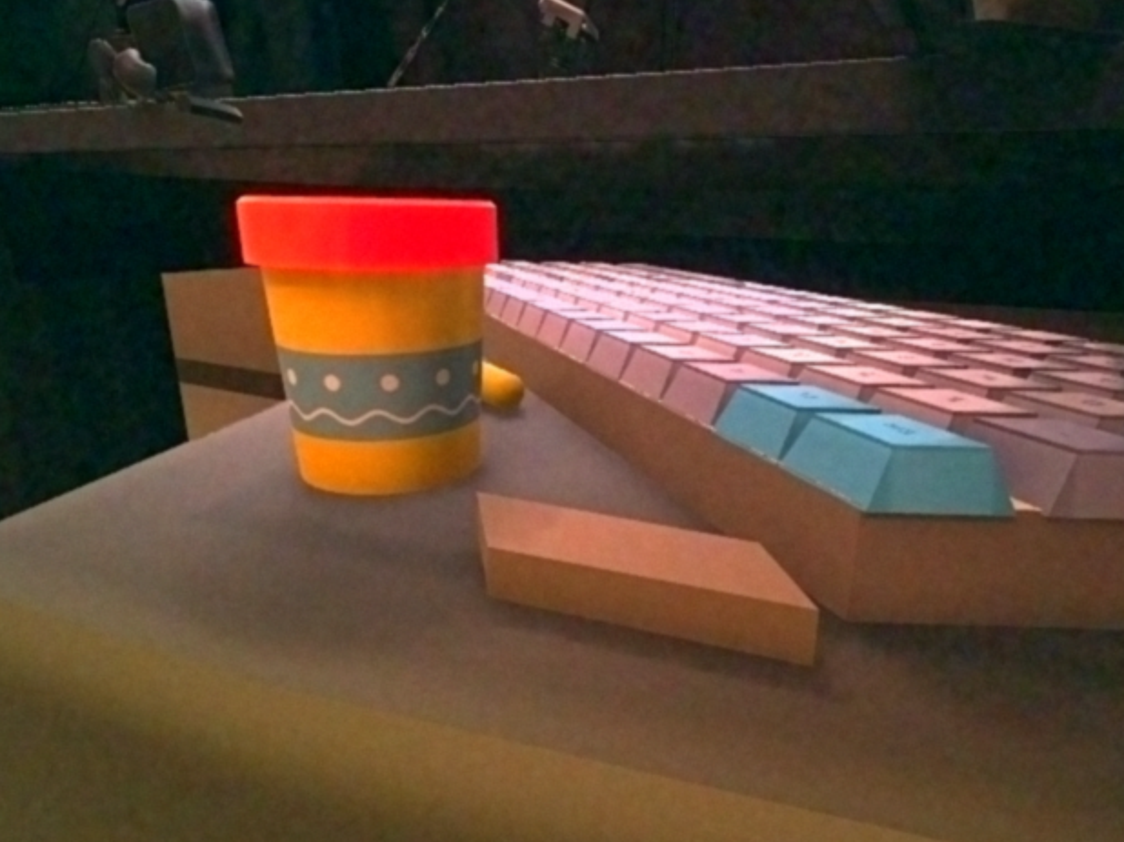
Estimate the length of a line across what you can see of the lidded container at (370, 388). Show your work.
Physical span ≈ 5.2 cm
Opposite edges: (367, 198), (367, 494)
Span in pixels = 494 - 198 = 296 px
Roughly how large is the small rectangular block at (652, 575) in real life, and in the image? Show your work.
Physical span ≈ 4.6 cm
Opposite edges: (478, 538), (818, 611)
Span in pixels = √((818 - 478)² + (611 - 538)²) = 348 px
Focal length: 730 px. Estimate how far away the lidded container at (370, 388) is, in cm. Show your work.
Distance = focal length × physical span / span in pixels = 730 × 5.2 / 296 = 12.8 cm
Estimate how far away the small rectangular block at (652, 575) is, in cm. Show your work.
Distance = focal length × physical span / span in pixels = 730 × 4.6 / 348 = 9.6 cm
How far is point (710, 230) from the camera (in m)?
1.05
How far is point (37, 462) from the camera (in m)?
0.88
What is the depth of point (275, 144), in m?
0.42
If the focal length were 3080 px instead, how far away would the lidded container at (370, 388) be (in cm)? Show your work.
Distance = focal length × physical span / span in pixels = 3080 × 5.2 / 296 = 54.1 cm
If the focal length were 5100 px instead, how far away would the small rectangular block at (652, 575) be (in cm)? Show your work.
Distance = focal length × physical span / span in pixels = 5100 × 4.6 / 348 = 67.4 cm
